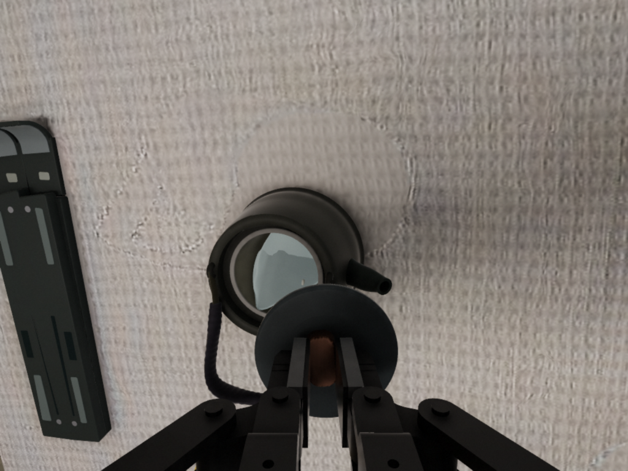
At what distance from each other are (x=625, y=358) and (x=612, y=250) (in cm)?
7.6

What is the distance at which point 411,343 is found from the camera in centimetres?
27.6

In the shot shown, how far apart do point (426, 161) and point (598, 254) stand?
12.3cm

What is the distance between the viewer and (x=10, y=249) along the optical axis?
301mm

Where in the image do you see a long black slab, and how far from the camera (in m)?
[24,153], 0.291 m

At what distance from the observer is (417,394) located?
0.285 m

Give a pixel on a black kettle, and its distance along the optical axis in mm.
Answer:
(311, 223), 220 mm

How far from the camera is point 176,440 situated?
0.308ft

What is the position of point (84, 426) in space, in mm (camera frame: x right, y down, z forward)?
(-202, 169, 330)

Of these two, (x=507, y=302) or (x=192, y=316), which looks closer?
(x=507, y=302)

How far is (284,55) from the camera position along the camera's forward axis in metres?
0.247

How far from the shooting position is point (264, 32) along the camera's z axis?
0.806ft

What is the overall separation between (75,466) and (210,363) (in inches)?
10.60

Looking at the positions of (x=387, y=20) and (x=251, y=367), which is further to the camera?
(x=251, y=367)

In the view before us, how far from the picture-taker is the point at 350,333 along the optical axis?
6.09 inches

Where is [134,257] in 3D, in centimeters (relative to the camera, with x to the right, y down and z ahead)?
(-14.4, 1.8, 30.1)

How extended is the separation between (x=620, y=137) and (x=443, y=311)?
151 millimetres

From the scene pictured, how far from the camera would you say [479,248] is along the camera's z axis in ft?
0.826

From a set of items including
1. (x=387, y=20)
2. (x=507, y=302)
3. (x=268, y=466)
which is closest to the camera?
(x=268, y=466)
